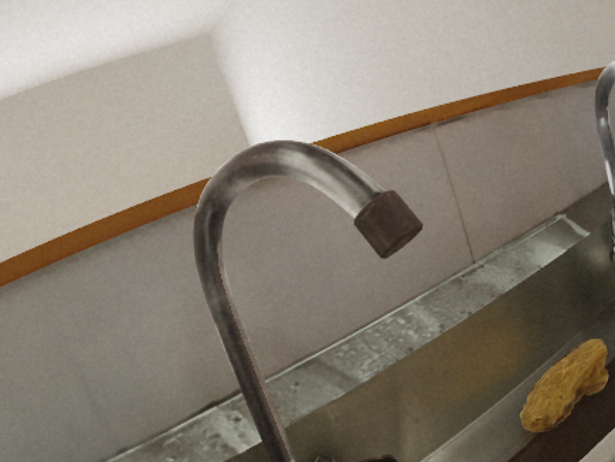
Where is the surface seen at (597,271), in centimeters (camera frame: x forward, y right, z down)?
(58.2, 37.7, 4.3)

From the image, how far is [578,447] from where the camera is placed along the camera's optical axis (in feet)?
1.440

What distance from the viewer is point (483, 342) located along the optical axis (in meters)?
0.478

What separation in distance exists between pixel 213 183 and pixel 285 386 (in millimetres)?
213

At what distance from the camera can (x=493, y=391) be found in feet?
1.594

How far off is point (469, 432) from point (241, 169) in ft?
1.187

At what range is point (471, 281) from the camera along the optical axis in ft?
1.664

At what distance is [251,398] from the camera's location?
1.029ft

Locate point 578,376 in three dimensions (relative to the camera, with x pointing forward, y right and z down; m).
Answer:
(0.431, 0.267, 0.135)

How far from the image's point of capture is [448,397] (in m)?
0.455

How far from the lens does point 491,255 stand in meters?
0.539

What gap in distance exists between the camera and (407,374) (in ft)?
1.417

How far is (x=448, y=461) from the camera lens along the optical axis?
0.421m

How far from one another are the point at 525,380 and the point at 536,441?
4.29 inches

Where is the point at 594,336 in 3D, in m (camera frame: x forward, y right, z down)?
(0.534, 0.348, 0.118)
